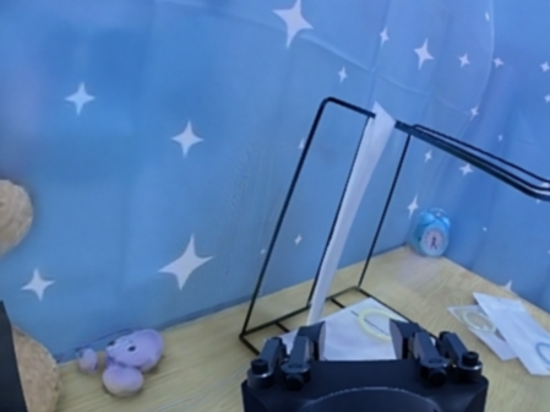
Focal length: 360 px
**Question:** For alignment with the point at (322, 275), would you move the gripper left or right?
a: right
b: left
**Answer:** b

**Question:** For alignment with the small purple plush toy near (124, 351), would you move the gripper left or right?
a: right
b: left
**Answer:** b

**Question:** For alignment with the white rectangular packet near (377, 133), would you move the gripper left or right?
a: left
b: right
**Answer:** b

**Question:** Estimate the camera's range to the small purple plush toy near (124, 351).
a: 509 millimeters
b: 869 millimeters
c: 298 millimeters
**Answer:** c

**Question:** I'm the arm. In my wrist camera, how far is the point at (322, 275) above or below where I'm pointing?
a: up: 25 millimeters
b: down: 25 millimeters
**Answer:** a

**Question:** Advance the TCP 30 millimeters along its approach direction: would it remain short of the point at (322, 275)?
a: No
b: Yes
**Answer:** b

